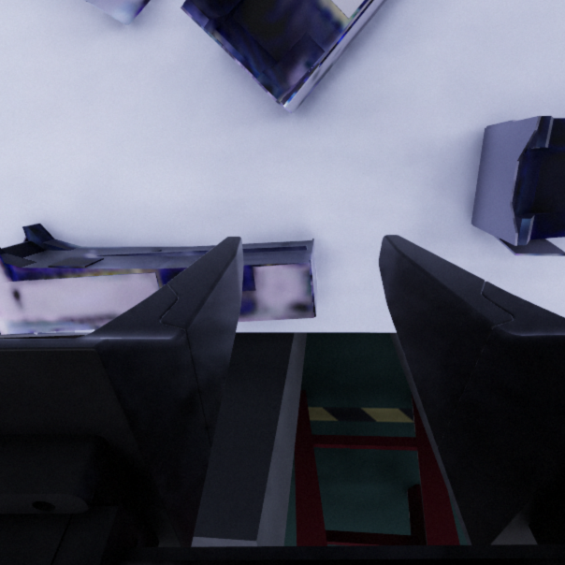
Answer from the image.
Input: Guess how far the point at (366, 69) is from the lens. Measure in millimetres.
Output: ~161 millimetres
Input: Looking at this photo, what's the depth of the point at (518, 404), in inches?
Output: ~2.2 inches
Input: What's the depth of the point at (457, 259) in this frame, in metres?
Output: ~0.183 metres
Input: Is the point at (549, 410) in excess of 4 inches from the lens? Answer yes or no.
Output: No
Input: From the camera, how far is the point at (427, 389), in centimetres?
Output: ~8.5 centimetres
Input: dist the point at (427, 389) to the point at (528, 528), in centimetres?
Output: ~2.9 centimetres
